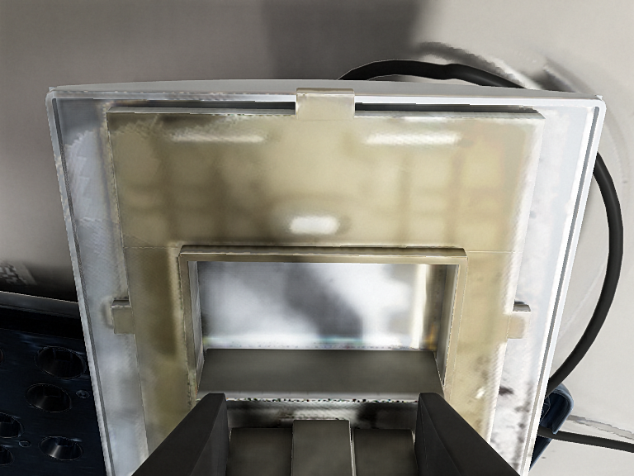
Depth reading at the spot at pixel (458, 366) (cm)? Answer in JSON. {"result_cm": 12.9}
The spot at pixel (88, 153) is how far from the camera (cm)? Answer in JSON. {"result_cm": 11.2}
Which is farther out, the spot at pixel (170, 435) or the spot at pixel (283, 398)? Answer in JSON. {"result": "spot at pixel (283, 398)"}
In terms of distance from the camera, does the spot at pixel (547, 31) exceed the spot at pixel (342, 411)? Answer in JSON. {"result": true}
